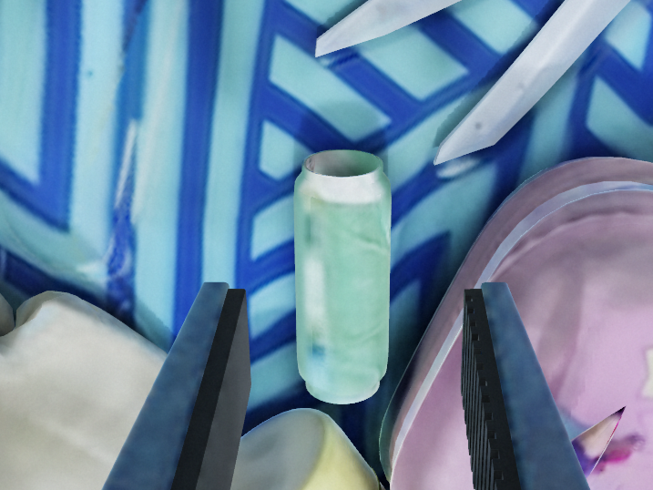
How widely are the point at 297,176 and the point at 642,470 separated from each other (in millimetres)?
101

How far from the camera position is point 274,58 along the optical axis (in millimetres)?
223

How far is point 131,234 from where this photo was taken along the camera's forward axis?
238 mm

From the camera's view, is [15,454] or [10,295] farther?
[10,295]

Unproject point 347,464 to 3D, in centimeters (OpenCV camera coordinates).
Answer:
(0.5, 5.0, 23.6)

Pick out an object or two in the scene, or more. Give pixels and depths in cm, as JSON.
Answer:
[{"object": "green thread spool", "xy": [358, 321], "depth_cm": 22.8}]

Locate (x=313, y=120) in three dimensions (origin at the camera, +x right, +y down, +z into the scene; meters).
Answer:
(-0.003, -0.028, 0.229)

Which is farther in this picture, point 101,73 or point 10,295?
point 10,295

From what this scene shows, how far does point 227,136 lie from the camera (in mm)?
229

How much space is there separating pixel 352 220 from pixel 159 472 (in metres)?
0.096

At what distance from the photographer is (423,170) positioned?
0.237 m

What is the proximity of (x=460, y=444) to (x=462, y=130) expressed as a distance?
0.225ft

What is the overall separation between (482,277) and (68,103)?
98 millimetres

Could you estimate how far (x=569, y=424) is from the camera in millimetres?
215

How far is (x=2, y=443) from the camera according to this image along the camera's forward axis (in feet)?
0.700

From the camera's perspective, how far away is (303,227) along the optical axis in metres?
0.222

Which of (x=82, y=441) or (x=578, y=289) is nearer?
(x=578, y=289)

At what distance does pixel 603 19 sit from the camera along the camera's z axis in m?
0.219
